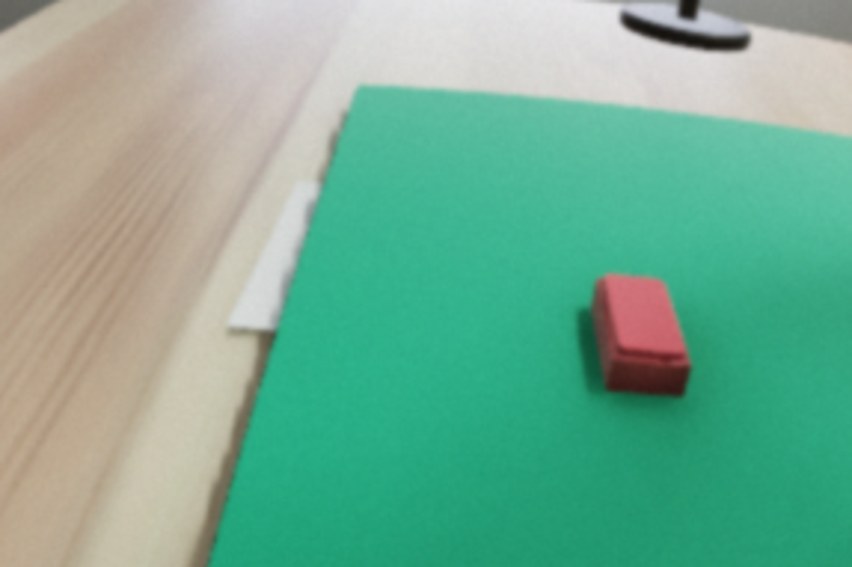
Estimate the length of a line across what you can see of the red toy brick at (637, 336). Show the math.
Physical size ≈ 1.7 cm
Endpoints: (596, 344), (679, 329)
Apparent size = √((679 − 596)² + (344 − 329)²) = 84 px
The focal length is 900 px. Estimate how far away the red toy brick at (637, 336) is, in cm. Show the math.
Distance = focal length × physical size / apparent size = 900 × 1.7 / 84 = 18.2 cm
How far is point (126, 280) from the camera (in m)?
0.216
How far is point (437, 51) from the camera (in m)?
0.407
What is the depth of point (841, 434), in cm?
16.4
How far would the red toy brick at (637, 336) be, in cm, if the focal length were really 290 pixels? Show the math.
Distance = focal length × physical size / apparent size = 290 × 1.7 / 84 = 5.9 cm
